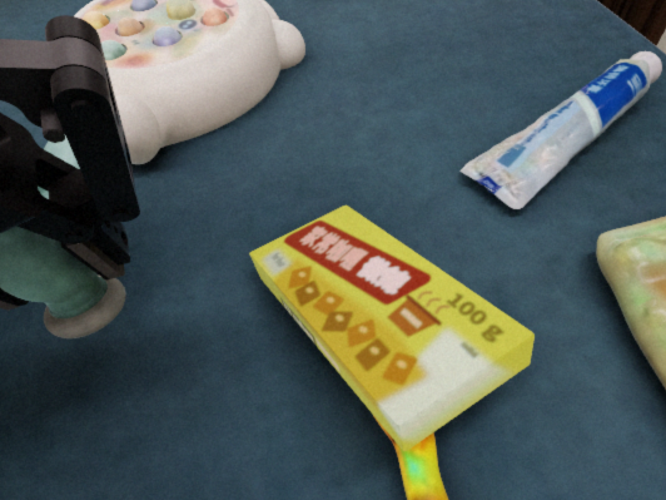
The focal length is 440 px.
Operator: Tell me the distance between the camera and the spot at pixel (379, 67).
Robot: Looks like 42.1 centimeters.
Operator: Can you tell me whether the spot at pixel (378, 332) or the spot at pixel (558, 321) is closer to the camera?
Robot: That would be the spot at pixel (378, 332).
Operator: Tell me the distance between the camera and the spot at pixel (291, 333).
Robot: Around 26.5 centimeters.
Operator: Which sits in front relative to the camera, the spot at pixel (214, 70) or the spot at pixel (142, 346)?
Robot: The spot at pixel (142, 346) sits closer.
